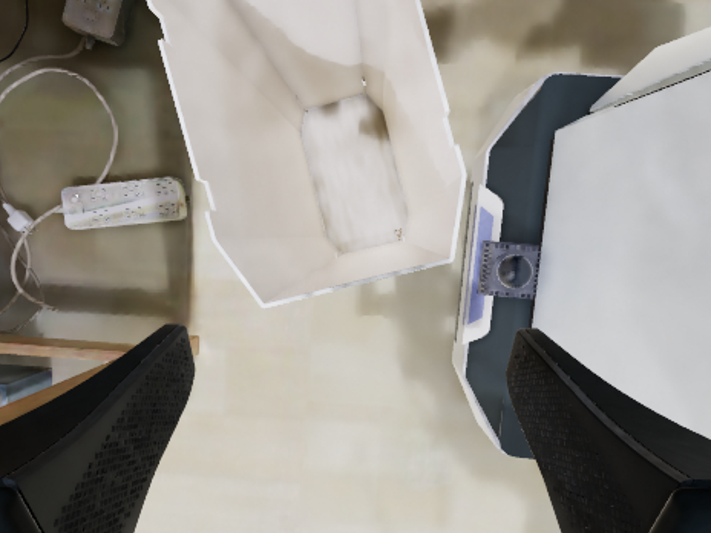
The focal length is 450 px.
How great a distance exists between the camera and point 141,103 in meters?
0.794

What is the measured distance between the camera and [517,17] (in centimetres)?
74.5

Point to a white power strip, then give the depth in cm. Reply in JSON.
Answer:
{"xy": [140, 193], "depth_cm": 77.3}

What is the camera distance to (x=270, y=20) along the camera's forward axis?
494 millimetres

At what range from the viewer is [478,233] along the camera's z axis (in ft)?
2.048

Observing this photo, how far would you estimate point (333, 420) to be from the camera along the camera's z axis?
31.47 inches

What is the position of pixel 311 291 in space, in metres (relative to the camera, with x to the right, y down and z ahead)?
(-0.031, 0.018, 0.316)

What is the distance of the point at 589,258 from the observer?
1.482ft

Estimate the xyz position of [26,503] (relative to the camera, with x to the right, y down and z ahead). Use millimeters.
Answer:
(-54, 39, 73)

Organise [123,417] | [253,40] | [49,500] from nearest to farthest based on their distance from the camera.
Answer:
1. [49,500]
2. [123,417]
3. [253,40]

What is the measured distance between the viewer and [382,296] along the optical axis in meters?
0.783

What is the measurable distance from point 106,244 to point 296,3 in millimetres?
563

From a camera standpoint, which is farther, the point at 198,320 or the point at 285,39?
the point at 198,320

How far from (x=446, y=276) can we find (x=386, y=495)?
41.2 cm

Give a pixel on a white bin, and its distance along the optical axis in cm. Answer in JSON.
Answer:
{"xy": [325, 161], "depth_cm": 76.7}

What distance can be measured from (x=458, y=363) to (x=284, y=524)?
1.514 ft

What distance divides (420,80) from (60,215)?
74.1 cm

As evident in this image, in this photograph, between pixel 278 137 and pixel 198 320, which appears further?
pixel 198 320

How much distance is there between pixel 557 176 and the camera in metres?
0.538
